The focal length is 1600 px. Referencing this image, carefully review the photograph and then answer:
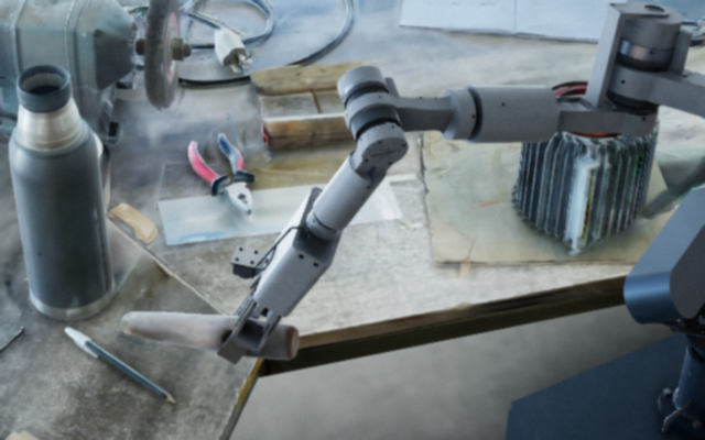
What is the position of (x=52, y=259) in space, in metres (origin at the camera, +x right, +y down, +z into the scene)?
(-0.333, 0.043, 1.776)

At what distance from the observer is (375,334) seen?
1860 millimetres

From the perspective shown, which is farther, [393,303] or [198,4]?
[198,4]

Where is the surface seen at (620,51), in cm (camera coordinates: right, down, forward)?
(26.7, -16.8, 159.6)

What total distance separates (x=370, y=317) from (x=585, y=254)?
11.14 inches

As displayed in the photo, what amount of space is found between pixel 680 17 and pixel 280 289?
482mm

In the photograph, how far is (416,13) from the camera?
2356 millimetres

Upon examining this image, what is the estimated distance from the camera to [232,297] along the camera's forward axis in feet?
6.15

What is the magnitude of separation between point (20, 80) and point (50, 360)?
1.067 ft

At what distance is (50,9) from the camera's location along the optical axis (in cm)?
203.3

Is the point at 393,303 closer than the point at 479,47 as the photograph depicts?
Yes

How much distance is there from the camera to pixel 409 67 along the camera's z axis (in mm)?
2250

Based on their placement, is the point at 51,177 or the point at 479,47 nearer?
the point at 51,177

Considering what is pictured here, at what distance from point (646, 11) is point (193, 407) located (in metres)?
0.64

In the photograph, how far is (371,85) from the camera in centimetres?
152.6

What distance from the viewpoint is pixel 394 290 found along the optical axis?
1889 millimetres

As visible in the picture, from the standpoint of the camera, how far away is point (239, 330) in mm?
1644

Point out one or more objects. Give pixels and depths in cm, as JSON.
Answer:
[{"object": "pen", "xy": [156, 389], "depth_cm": 175.0}, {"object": "grey thermos flask", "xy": [65, 256], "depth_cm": 177.4}, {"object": "power cord", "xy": [225, 44], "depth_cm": 220.9}]
